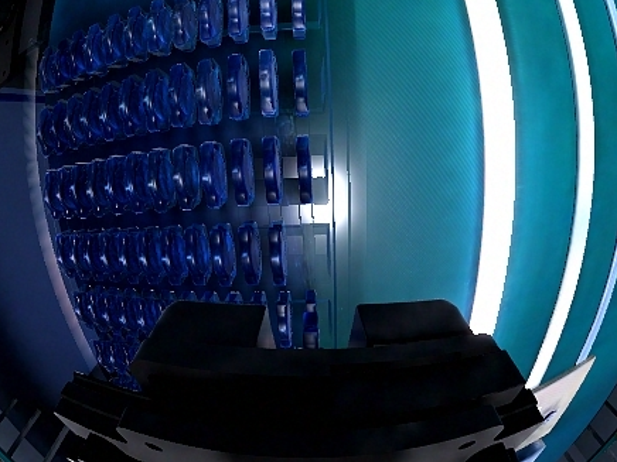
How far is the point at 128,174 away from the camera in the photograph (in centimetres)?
17.3

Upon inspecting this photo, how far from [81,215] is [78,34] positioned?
155mm

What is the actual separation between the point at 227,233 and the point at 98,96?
0.528ft

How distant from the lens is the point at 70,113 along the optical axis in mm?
156

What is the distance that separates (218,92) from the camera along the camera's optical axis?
0.596 feet

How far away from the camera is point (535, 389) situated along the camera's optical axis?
321 millimetres

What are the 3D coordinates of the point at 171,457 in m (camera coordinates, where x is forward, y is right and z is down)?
(0.026, -0.018, 0.030)

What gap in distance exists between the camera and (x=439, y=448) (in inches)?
0.96

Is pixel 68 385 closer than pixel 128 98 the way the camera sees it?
Yes

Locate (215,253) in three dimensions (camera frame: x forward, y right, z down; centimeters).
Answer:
(19.0, -6.4, 1.6)

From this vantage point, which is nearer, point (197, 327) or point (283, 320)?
point (197, 327)

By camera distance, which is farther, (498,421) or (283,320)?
(283,320)

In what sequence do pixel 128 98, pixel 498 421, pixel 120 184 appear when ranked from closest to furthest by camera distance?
pixel 498 421, pixel 128 98, pixel 120 184

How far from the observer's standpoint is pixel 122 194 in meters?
0.188

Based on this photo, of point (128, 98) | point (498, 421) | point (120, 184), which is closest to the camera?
point (498, 421)

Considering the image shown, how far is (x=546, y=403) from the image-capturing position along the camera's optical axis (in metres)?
0.337

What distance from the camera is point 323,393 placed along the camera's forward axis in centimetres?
3.9

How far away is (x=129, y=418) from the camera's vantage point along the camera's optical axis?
0.025 m

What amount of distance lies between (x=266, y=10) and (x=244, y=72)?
0.047m

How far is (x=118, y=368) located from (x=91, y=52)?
0.296 meters

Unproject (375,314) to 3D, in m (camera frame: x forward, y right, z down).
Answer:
(0.046, 0.011, 0.014)

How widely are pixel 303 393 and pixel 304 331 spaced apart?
104 mm

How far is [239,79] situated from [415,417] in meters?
0.187
